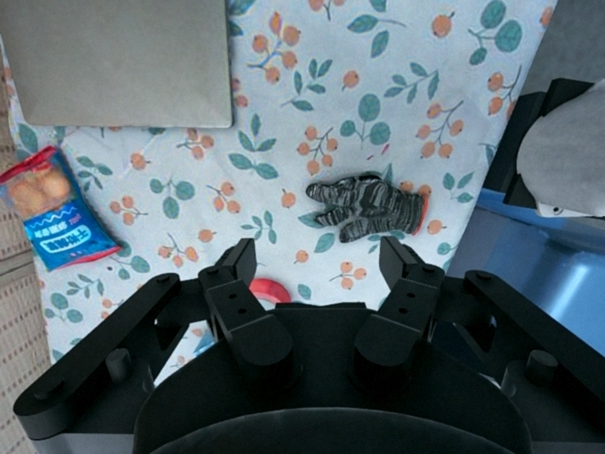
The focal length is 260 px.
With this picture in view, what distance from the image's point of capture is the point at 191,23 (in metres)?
0.328

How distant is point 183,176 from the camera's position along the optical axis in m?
0.404

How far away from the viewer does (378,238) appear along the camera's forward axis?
1.380 ft

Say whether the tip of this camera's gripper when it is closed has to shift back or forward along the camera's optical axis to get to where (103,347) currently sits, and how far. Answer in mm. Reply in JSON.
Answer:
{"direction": "back", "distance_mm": 84}

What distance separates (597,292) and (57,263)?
0.871 m

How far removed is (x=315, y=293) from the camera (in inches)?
18.14

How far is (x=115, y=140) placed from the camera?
39.4 cm

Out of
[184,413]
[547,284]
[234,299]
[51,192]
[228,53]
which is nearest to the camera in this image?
[184,413]

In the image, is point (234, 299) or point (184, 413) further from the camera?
point (234, 299)

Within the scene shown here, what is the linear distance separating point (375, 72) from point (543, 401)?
0.385 m

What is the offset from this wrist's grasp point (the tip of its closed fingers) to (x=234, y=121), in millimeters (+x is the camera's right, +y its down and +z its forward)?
(-106, -165, 215)

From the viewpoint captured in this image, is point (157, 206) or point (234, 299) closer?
point (234, 299)

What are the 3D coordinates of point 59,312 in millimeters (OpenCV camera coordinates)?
(-468, 164, 496)

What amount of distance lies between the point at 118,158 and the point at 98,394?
0.438 m

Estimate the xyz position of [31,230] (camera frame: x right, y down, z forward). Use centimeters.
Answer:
(-41.7, 0.5, 39.7)

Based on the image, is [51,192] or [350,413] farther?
[51,192]

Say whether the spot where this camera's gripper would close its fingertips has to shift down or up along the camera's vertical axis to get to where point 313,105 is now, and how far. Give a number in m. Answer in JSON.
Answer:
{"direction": "up", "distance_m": 0.186}

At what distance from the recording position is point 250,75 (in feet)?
1.165

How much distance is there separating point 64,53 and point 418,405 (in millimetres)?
523

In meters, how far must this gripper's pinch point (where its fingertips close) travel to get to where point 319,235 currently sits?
0.271

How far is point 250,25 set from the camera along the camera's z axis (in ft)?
1.115

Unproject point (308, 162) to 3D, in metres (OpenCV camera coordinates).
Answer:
(0.009, -0.097, 0.389)

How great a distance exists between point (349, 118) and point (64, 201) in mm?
450

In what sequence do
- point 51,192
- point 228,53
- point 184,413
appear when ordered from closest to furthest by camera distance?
point 184,413
point 228,53
point 51,192

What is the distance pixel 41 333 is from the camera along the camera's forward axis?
0.603 meters

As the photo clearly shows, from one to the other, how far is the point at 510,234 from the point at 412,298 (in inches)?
22.26

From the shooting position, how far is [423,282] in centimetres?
9.6
